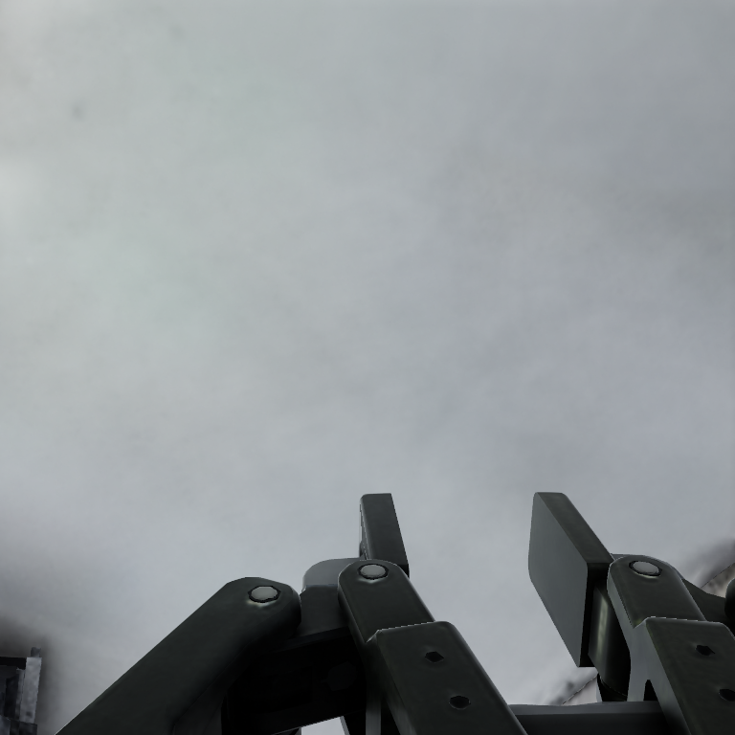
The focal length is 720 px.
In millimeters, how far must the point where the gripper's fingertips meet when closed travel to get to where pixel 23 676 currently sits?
182

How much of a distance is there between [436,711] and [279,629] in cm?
3.5

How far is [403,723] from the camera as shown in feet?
0.273

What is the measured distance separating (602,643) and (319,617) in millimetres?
51

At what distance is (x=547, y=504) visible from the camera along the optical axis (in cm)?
15.7

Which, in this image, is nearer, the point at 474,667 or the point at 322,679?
the point at 474,667

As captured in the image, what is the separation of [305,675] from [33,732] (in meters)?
0.179

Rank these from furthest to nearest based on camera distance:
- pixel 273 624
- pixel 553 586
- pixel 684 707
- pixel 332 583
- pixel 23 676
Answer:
1. pixel 23 676
2. pixel 553 586
3. pixel 332 583
4. pixel 273 624
5. pixel 684 707

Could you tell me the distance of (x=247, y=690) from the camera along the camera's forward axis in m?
0.110

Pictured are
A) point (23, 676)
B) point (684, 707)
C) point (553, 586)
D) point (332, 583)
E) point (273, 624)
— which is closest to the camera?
point (684, 707)

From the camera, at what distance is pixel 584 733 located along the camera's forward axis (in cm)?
8.7

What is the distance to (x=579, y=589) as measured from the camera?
13.5 cm

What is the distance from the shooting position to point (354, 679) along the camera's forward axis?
0.116 meters

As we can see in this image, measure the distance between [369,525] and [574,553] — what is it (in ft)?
0.132

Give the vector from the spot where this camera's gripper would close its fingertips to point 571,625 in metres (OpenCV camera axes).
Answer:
(0.018, 0.012, -0.029)

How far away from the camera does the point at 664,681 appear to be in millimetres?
90

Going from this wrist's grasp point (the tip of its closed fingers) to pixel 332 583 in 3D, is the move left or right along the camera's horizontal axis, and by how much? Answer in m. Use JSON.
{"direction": "left", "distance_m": 0.028}

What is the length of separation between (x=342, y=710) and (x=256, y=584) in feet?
0.081

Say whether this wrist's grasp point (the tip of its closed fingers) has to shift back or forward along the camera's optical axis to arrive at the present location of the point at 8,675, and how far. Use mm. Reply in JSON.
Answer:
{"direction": "forward", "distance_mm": 85}

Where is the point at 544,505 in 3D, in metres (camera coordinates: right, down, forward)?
(0.039, 0.031, 0.159)

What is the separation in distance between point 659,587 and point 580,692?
17.6cm

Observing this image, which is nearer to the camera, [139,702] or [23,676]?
[139,702]

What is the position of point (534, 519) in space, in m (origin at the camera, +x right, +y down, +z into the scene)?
(0.039, 0.035, 0.166)

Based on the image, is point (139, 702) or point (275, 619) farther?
point (275, 619)

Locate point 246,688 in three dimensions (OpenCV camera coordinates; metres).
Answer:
(-0.019, 0.049, 0.110)

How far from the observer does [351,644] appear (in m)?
0.115

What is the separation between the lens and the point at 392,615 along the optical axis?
0.351ft
